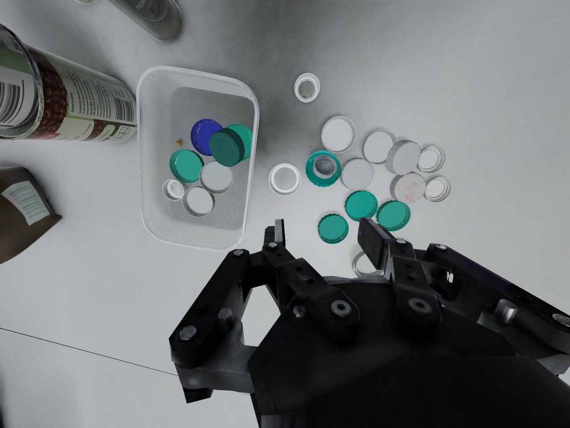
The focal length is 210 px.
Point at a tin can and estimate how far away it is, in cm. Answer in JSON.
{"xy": [72, 94], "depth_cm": 17.8}
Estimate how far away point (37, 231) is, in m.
0.270
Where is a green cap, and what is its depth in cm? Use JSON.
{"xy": [400, 218], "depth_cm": 28.7}
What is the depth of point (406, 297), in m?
0.073
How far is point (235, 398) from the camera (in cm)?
39.9
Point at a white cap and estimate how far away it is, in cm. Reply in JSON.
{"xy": [405, 184], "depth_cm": 26.4}
